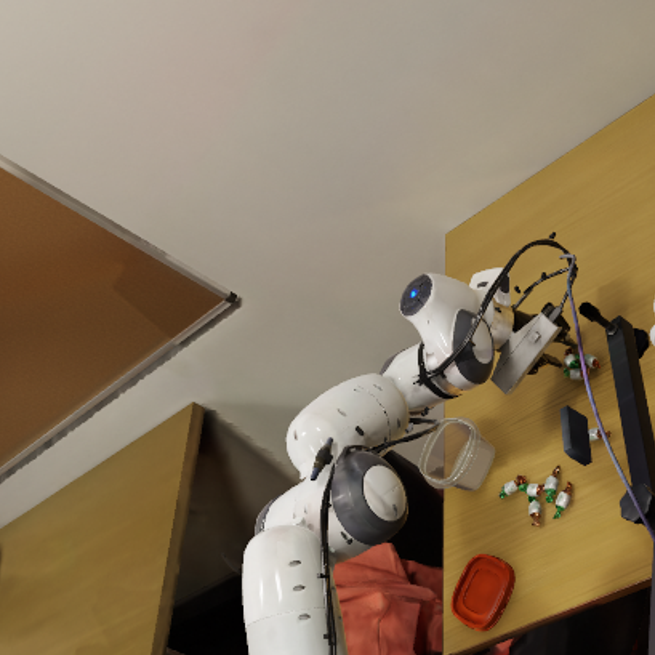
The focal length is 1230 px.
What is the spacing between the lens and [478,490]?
2.06 metres

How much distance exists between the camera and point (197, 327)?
2797mm

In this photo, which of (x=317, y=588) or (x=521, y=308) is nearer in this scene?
(x=317, y=588)

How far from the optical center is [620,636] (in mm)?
2014

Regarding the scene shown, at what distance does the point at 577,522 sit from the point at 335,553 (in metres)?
0.52

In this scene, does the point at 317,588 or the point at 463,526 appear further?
the point at 463,526

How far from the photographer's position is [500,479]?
2028mm

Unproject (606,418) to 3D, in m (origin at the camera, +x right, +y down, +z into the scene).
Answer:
(0.433, 0.142, 1.900)

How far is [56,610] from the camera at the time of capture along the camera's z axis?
120.76 inches

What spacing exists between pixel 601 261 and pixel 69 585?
1665 millimetres

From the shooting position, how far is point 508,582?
1888mm

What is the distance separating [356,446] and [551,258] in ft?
2.71

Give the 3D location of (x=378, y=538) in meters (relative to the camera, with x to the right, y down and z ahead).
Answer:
(0.060, 0.247, 1.447)

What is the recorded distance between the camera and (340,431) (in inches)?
60.11

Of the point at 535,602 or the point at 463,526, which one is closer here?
the point at 535,602

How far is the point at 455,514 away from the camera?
2076 millimetres

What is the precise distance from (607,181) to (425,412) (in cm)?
75.2
